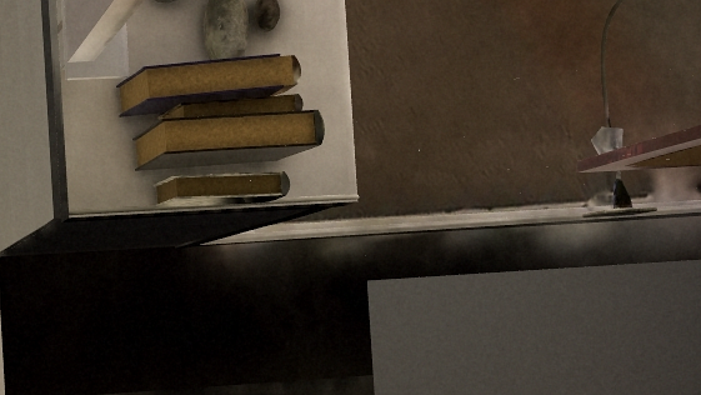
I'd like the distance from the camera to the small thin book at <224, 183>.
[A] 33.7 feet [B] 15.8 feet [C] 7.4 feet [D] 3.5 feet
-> C
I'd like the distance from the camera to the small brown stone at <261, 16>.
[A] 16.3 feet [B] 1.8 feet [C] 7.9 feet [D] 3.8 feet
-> C
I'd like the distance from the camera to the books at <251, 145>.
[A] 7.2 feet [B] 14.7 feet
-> A
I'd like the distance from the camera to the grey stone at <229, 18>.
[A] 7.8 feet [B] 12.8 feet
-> A
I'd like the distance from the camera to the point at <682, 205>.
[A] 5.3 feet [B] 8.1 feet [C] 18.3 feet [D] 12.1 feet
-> D
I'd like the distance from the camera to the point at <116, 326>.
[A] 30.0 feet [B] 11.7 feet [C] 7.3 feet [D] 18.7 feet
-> B
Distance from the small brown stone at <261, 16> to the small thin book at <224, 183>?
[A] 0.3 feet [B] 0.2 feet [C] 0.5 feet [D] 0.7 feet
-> D
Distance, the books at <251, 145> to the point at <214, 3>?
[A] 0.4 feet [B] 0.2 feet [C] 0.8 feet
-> C
